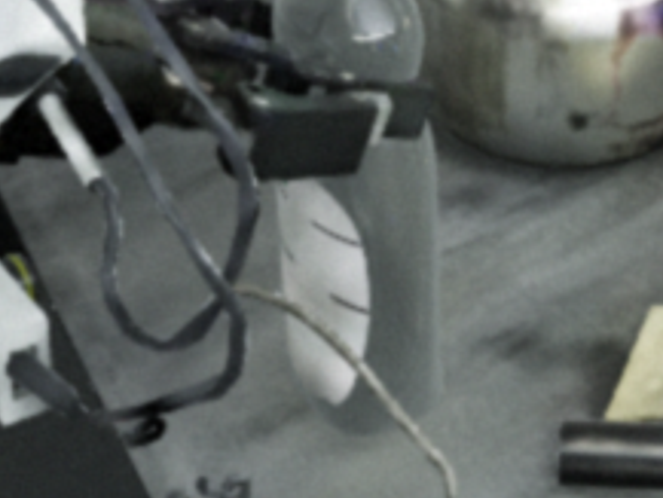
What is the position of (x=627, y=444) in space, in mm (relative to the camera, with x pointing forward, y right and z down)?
(867, 128, 85)

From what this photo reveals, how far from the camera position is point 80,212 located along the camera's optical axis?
105.2 cm

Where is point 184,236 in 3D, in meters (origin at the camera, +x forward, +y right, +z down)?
(0.513, -0.037, -0.003)

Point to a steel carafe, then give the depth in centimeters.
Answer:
(609,38), 100.1 centimeters

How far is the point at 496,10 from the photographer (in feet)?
3.31

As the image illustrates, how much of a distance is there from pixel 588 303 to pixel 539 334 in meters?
0.03

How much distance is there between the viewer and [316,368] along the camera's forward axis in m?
0.84

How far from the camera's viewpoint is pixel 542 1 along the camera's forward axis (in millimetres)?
1000

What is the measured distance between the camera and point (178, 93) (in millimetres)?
686

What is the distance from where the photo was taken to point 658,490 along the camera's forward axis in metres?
0.88

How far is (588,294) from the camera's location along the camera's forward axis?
3.236 feet

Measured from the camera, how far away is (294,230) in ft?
2.66
